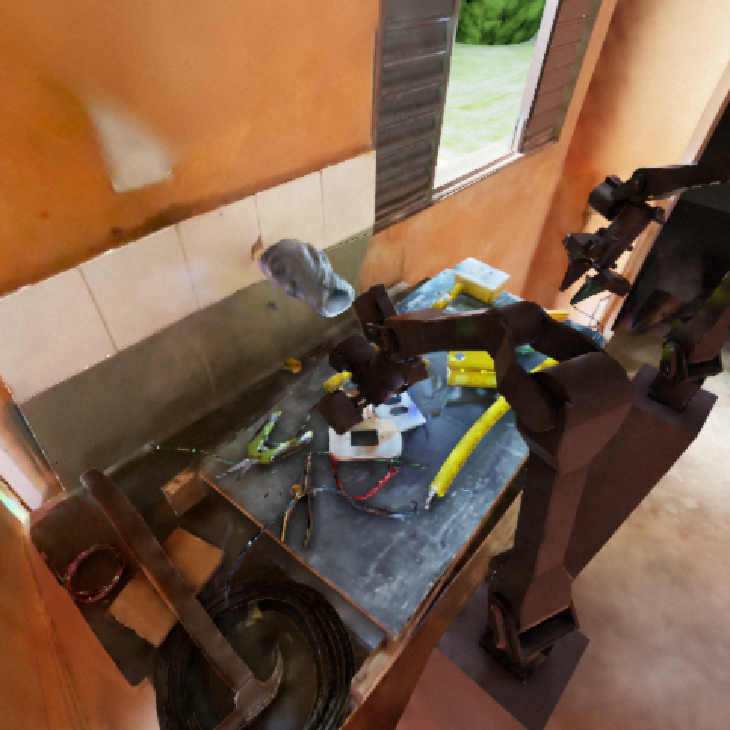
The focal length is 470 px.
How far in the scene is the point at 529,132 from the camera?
5.134ft

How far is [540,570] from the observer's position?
0.458 m

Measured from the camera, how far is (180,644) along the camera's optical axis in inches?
23.97

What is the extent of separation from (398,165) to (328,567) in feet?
2.965

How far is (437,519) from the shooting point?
2.271 ft

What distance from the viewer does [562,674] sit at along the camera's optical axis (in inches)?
21.40

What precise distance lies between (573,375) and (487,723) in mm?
493

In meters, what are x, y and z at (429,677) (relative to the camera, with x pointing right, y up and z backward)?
(0.091, -0.438, -0.625)

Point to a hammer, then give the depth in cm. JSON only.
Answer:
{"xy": [165, 572], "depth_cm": 64.5}

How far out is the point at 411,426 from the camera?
2.679 ft

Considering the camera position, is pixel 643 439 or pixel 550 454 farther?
pixel 643 439

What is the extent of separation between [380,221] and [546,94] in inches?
31.61

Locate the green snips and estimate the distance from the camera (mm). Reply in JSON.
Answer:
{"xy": [256, 443], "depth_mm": 766}

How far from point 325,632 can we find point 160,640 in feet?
0.740

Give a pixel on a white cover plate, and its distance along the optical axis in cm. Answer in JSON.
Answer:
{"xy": [390, 445], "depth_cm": 77.8}

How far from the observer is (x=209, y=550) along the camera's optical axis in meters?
0.703

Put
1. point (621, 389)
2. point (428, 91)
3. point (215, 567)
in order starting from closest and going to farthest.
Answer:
point (621, 389), point (215, 567), point (428, 91)

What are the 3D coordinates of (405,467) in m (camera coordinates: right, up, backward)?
(0.066, -0.171, -0.761)

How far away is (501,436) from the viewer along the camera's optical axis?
32.36 inches

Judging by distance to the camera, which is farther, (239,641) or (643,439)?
(643,439)
